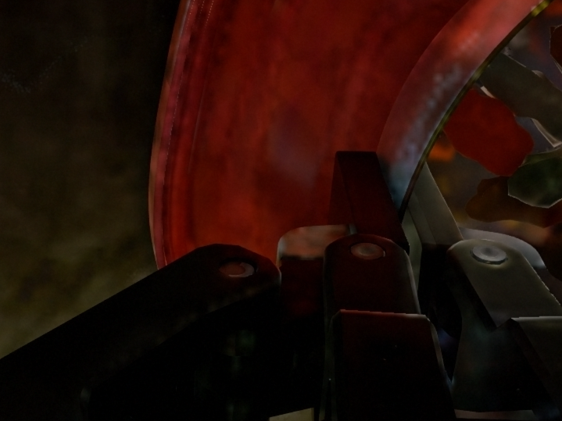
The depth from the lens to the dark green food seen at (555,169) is 206 millimetres.
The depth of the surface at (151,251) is 236 millimetres.
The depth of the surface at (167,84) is 207 millimetres.
